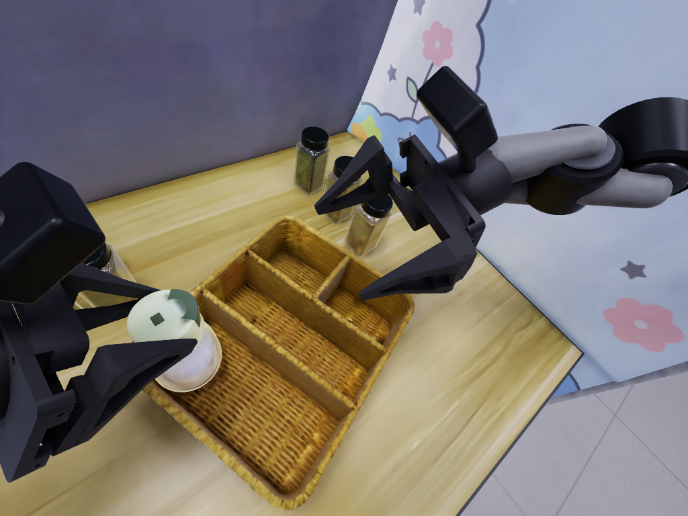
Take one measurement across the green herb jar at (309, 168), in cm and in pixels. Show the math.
Real span ≈ 5.3 cm
Endpoints: (295, 166), (326, 171)
Span in the image = sqrt((326 - 295)^2 + (171 - 166)^2) = 31 px
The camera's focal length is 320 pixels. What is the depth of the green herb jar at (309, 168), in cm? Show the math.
Distance = focal length * real span / span in the image = 320 * 5.3 / 31 = 54.7 cm
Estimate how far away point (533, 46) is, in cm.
39.6
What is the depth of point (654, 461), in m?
1.20
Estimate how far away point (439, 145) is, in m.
0.55
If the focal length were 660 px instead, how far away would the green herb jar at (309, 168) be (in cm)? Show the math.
Distance = focal length * real span / span in the image = 660 * 5.3 / 31 = 112.8 cm
